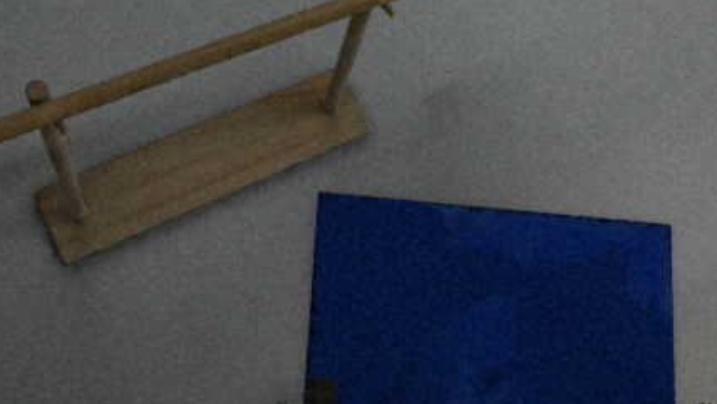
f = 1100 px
distance camera the wooden rod @ x=146, y=72
No need to be exact. Approximately 31 in.
Range to the light wooden rack @ x=121, y=202? No need to be exact. The depth is 44 in.
Measure the wooden rod @ x=146, y=72 to the light wooden rack @ x=121, y=202, straight line. No need to be exact. 14 in
What depth does the camera see the spot at pixel x=14, y=396 at? No need to be exact. It's about 43 in away.
